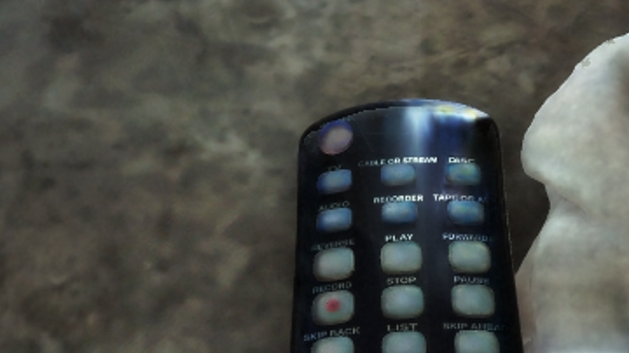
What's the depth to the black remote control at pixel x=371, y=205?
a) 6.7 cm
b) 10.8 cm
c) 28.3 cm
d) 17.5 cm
d
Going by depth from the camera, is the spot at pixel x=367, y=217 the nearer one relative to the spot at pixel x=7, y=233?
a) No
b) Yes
b
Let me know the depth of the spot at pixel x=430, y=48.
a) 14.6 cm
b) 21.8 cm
b
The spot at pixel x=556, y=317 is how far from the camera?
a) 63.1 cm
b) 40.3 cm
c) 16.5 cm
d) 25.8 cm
c
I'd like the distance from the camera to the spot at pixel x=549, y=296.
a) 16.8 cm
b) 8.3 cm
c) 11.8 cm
a
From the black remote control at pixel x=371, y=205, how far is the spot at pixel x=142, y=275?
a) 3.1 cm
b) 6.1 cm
b
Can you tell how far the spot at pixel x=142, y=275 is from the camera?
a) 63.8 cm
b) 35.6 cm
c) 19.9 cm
c
